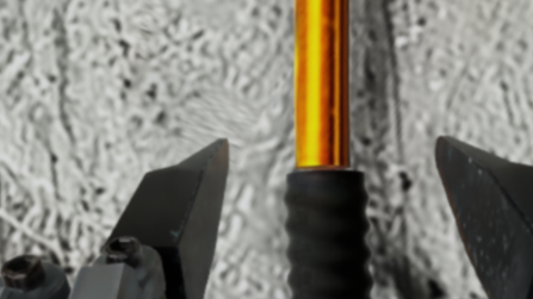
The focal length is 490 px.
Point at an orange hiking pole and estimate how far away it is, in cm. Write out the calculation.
Location: (313, 254)
Opposite edges: (283, 204), (369, 201)
Size in the image = sqrt((369 - 283)^2 + (204 - 201)^2) = 86 px
True size ≈ 2.8 cm
Depth = focal length * true size / size in the image = 490 * 2.8 / 86 = 16.0 cm
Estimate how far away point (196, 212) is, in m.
0.090
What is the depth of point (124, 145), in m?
0.187
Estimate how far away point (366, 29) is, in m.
0.182
